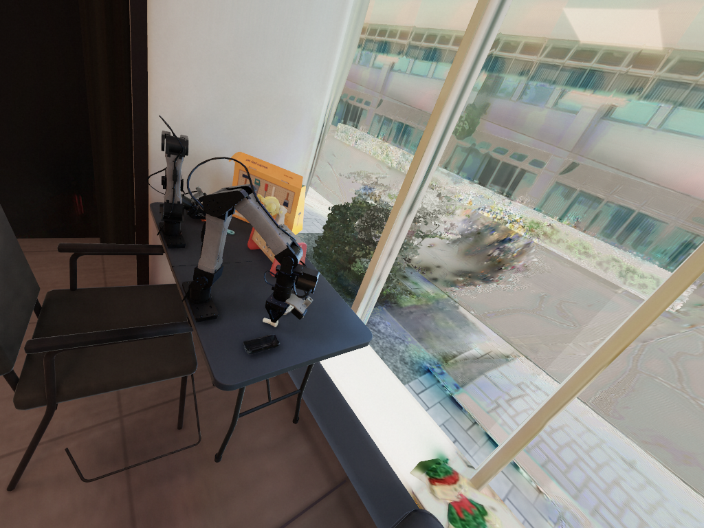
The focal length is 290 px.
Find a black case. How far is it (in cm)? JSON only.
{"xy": [251, 346], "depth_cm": 92.2}
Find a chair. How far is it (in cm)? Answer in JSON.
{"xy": [89, 351], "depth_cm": 102.9}
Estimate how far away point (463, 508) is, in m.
1.05
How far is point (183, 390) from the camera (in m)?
1.20
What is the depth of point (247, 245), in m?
1.40
